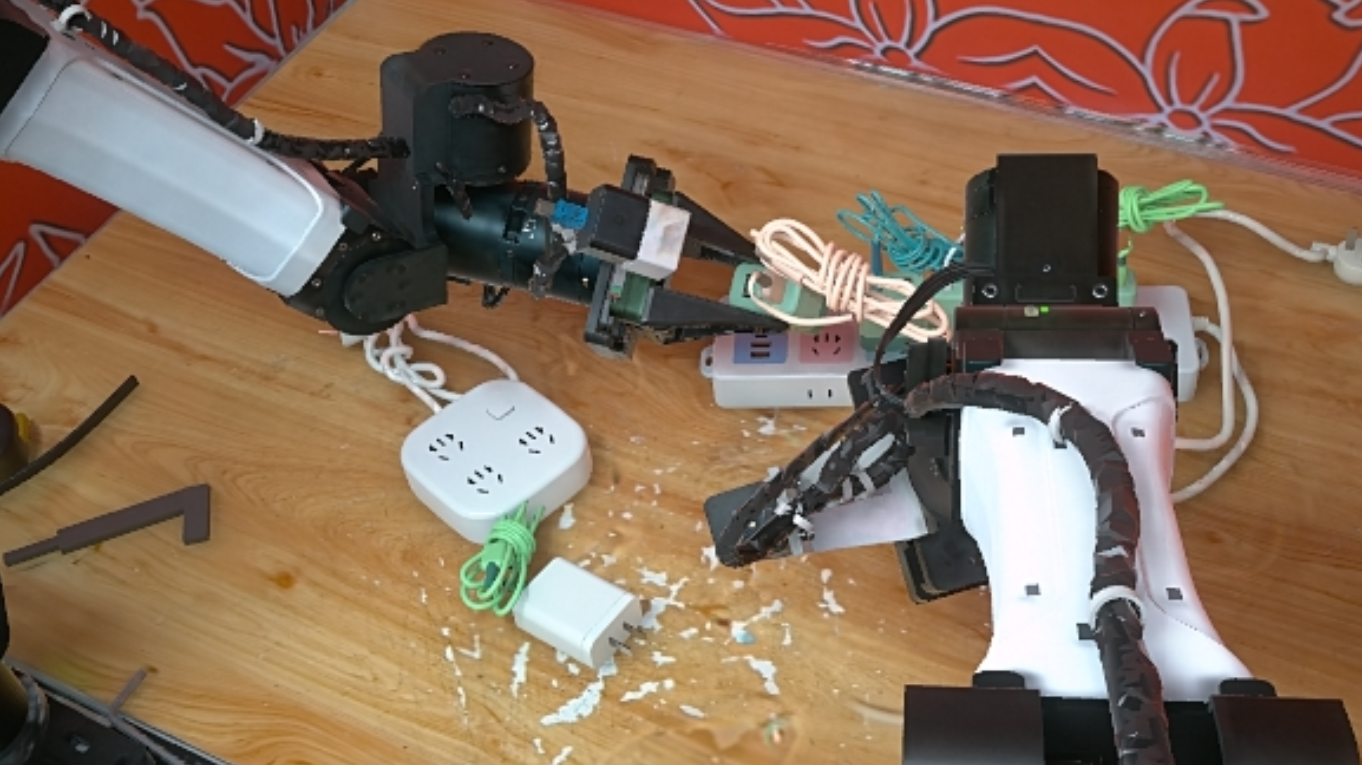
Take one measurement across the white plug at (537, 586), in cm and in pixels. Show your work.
Real span ≈ 10.3 cm
Edges: (486, 536), (611, 658)
Span in pixels = √((611 - 486)² + (658 - 536)²) = 175 px
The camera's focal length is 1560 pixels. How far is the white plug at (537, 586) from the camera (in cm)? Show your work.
Distance from the camera = focal length · real span / span in pixels = 1560 · 10.3 / 175 = 91.8 cm
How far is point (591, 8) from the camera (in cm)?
134.7
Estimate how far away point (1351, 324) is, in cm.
100.7
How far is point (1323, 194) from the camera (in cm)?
109.1
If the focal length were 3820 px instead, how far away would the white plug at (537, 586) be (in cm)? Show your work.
Distance from the camera = focal length · real span / span in pixels = 3820 · 10.3 / 175 = 224.8 cm
